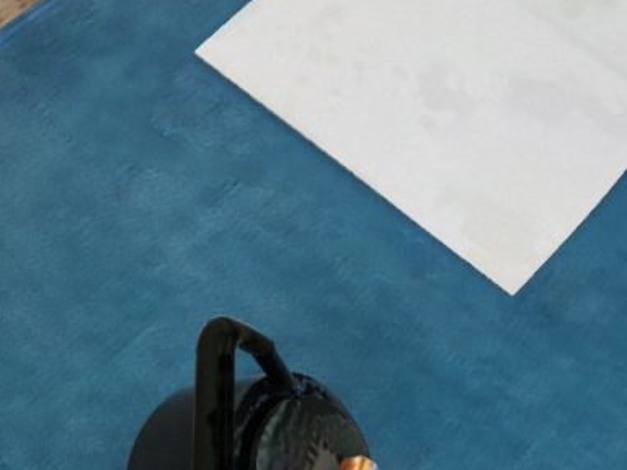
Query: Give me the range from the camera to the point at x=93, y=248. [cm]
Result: approximately 32.2 cm
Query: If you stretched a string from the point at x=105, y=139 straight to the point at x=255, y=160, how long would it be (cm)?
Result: approximately 8.2 cm
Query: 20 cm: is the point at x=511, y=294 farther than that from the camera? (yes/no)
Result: yes
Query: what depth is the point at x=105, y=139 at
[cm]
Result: approximately 34.9 cm
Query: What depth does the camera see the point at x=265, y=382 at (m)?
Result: approximately 0.214 m
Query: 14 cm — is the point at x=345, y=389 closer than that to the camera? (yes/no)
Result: no
